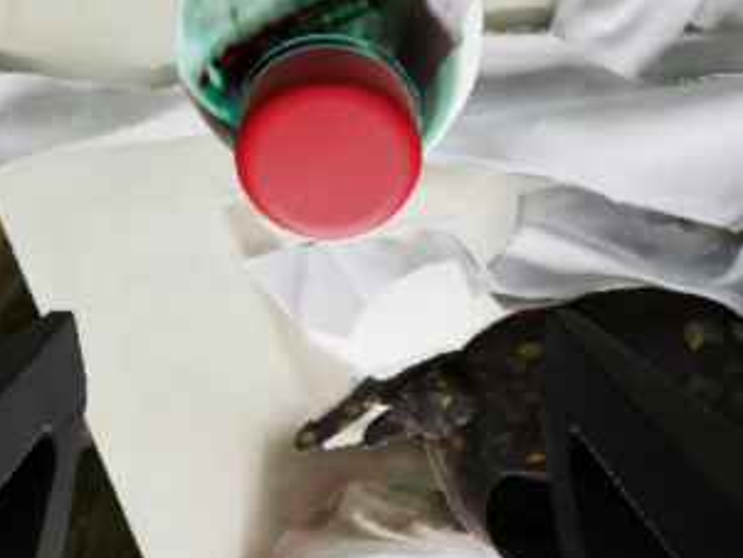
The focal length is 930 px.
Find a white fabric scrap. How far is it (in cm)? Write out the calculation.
Pixel: (324, 290)
Edges: (279, 304), (468, 250)
Span in pixels = √((468 − 279)² + (304 − 250)²) = 197 px
Physical span ≈ 8.6 cm
Distance from the camera = focal length × physical span / span in pixels = 930 × 8.6 / 197 = 40.6 cm
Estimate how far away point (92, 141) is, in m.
0.361
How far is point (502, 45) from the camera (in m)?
0.349
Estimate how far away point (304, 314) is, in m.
0.411
